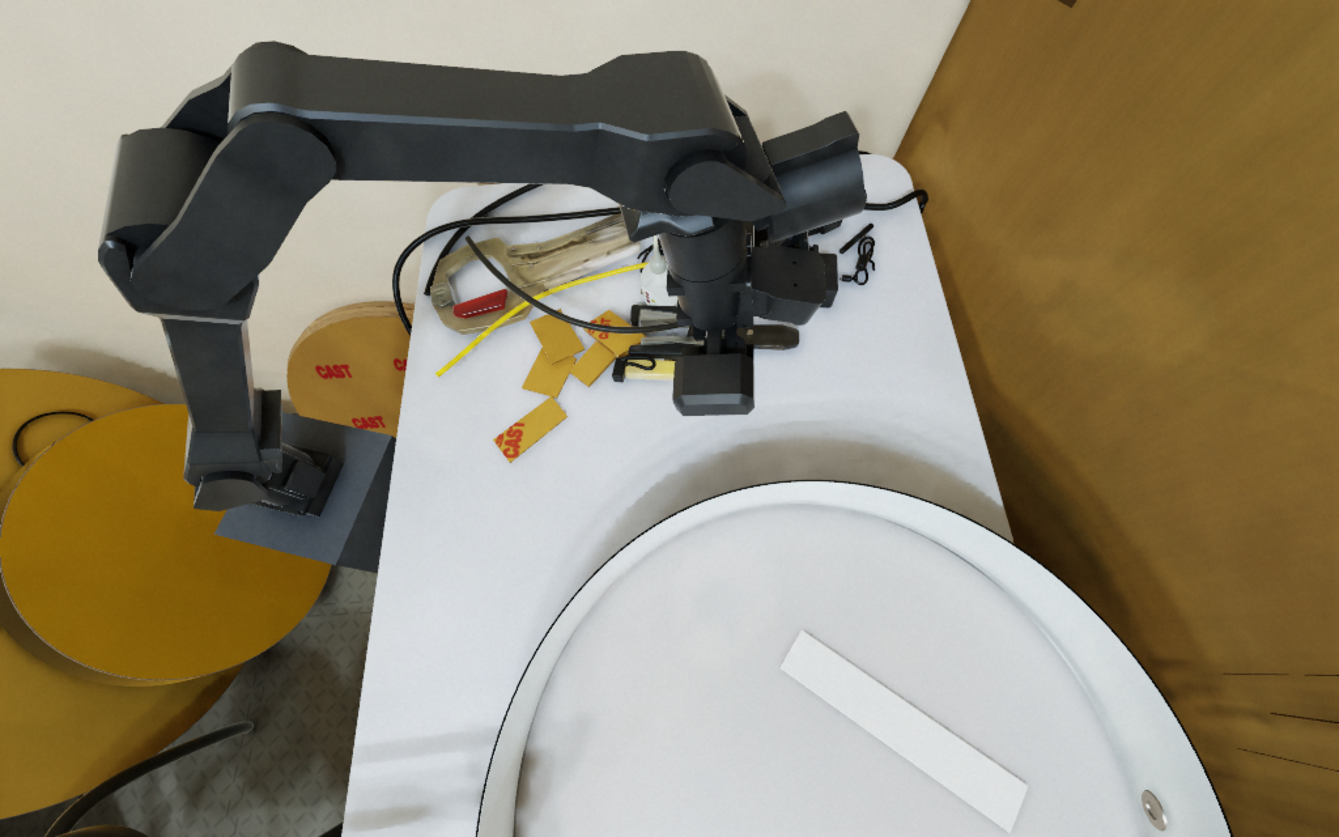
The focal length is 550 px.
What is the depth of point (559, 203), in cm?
70.1
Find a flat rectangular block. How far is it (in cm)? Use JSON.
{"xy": [538, 424], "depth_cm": 58.6}
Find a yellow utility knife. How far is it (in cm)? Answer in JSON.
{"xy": [628, 368], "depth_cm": 59.4}
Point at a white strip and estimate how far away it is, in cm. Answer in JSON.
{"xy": [922, 750], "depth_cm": 45.6}
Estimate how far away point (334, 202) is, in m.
0.789
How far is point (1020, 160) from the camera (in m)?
0.534
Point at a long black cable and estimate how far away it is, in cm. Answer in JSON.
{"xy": [408, 253], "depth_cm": 68.1}
